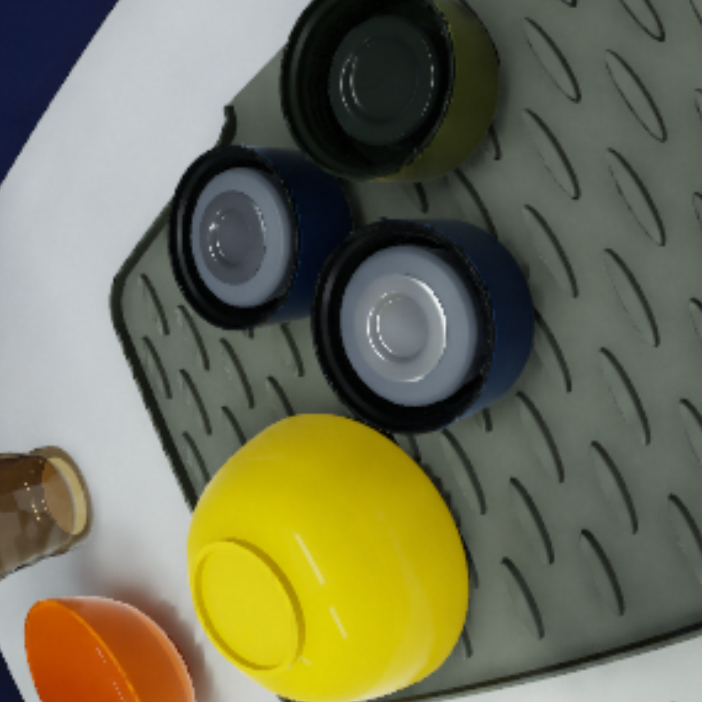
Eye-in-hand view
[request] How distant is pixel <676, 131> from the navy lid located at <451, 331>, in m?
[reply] 0.087 m
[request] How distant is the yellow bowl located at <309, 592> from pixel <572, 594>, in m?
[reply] 0.088 m
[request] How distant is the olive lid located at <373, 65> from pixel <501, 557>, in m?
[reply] 0.170 m
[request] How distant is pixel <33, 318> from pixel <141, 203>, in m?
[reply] 0.128 m
